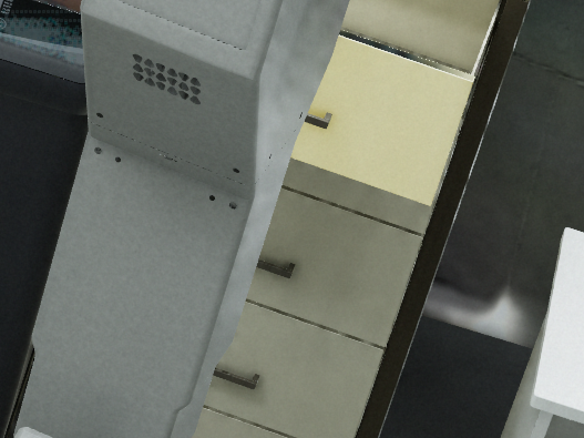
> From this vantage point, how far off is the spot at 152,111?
About 10.8 feet.
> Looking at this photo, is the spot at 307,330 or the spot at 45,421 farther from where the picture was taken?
It's the spot at 307,330.
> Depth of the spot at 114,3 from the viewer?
10.3 feet, roughly.
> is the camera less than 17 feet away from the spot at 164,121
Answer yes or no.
Yes.
